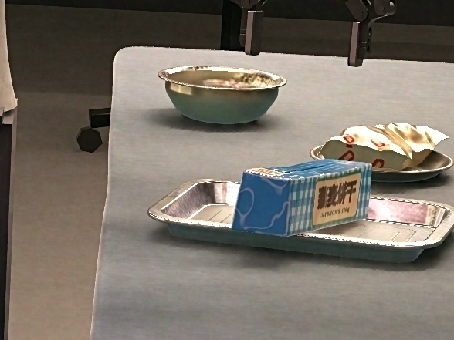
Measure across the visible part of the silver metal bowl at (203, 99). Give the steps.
True size ≈ 11.1 cm
Opposite edges: (166, 91), (276, 98)
Size in the image = √((276 − 166)² + (98 − 91)²) = 110 px
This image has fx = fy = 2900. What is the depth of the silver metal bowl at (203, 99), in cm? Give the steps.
Depth = focal length × true size ÷ size in the image = 2900 × 11.1 ÷ 110 = 292.6 cm
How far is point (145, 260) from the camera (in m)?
2.331
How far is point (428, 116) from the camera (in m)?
3.029
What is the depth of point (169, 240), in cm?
240.4
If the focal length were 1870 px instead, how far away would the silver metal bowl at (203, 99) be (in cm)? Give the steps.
Depth = focal length × true size ÷ size in the image = 1870 × 11.1 ÷ 110 = 188.7 cm
